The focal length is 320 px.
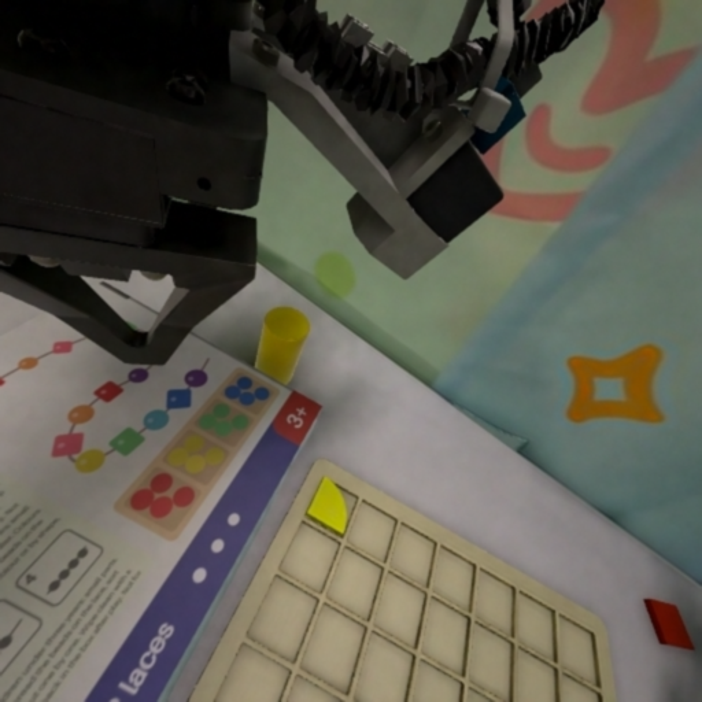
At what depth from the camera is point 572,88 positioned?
0.176 metres

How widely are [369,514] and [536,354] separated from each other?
0.168 m

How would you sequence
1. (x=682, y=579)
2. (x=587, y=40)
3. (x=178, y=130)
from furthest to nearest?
(x=682, y=579) > (x=587, y=40) > (x=178, y=130)

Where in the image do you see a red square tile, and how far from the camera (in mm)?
(665, 634), 222 mm

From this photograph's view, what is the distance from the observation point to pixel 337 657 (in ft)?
0.520

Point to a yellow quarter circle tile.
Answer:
(325, 498)

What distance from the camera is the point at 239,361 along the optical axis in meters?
0.206

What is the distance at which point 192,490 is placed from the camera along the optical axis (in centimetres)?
15.5

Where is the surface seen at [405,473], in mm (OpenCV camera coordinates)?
(39, 89, 235)

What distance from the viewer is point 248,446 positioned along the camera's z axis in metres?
0.176

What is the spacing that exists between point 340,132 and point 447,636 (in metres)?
0.242

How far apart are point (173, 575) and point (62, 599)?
0.119ft

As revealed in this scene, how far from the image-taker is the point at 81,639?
0.116 metres

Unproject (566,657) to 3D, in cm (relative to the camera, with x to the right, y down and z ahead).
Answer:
(13.0, 18.4, 19.4)

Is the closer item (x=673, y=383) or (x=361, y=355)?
(x=673, y=383)

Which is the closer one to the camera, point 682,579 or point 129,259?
point 129,259

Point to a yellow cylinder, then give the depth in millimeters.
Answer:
(281,344), 202 millimeters

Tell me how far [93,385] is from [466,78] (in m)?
0.202

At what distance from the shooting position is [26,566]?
4.78 inches

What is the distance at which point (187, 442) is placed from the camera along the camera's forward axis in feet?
0.547
